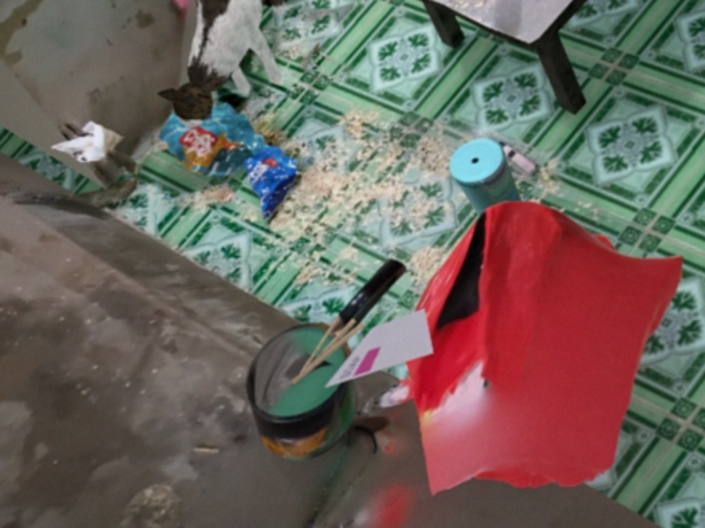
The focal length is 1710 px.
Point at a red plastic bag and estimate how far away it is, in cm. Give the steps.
Pixel: (528, 375)
Edge pixels: (480, 478), (574, 221)
Apparent span = sqrt((574 - 480)**2 + (478 - 221)**2) = 274 px
Real span ~ 50.3 cm
Depth = focal length * real span / apparent span = 1710 * 50.3 / 274 = 313.9 cm
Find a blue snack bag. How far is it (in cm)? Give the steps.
Pixel: (279, 176)
Edge pixels: (251, 188), (297, 170)
Apparent span = sqrt((297 - 251)**2 + (188 - 170)**2) = 49 px
Real span ~ 10.7 cm
Depth = focal length * real span / apparent span = 1710 * 10.7 / 49 = 373.4 cm
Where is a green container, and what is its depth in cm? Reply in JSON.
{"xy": [286, 363], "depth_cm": 321.7}
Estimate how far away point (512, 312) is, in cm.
300.3
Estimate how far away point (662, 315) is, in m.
3.12
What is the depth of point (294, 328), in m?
3.14
